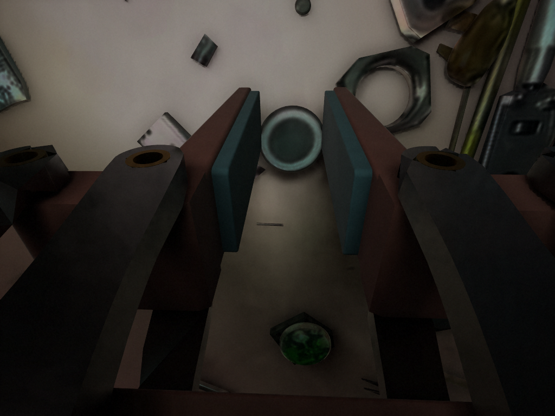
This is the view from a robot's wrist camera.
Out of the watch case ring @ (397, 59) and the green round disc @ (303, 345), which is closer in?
the watch case ring
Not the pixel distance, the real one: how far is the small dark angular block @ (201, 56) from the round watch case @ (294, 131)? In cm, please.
4.9 cm
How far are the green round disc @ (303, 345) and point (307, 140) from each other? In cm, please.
10.5 cm
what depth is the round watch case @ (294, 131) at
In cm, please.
10.7 cm
